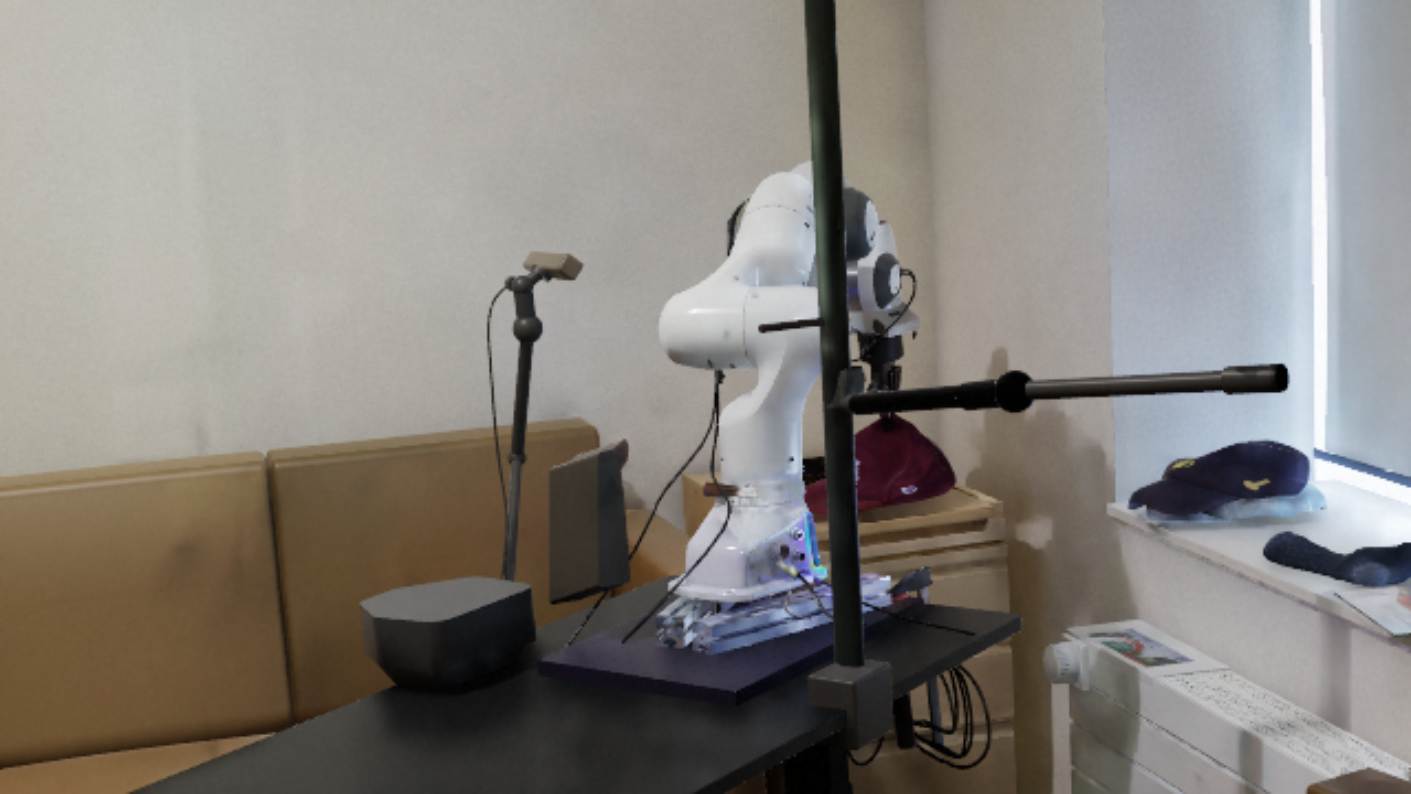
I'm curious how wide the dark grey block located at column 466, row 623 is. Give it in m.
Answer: 0.22 metres, roughly.
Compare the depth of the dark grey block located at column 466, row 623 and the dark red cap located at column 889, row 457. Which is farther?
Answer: The dark red cap.
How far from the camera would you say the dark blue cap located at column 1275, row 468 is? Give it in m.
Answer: The camera is 3.40 metres from the dark blue cap located at column 1275, row 468.
